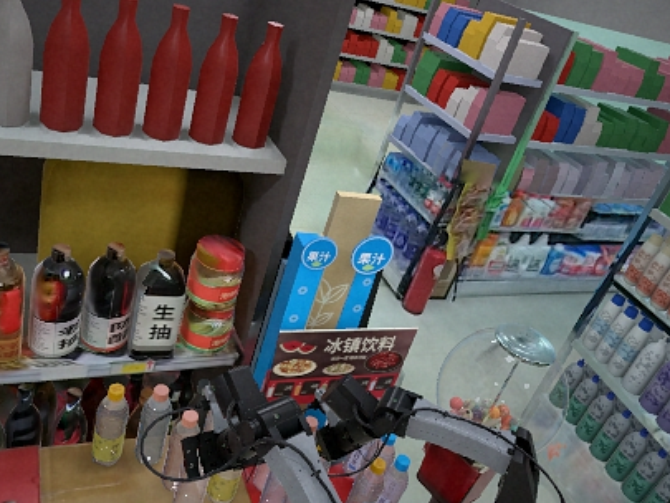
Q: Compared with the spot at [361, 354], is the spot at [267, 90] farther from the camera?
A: Nope.
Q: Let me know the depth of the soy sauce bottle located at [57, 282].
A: 113.8 centimetres.
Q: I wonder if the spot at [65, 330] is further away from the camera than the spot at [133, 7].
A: Yep.
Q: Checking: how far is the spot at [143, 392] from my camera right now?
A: 138.2 centimetres.
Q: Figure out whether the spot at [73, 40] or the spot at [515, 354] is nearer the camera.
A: The spot at [73, 40].
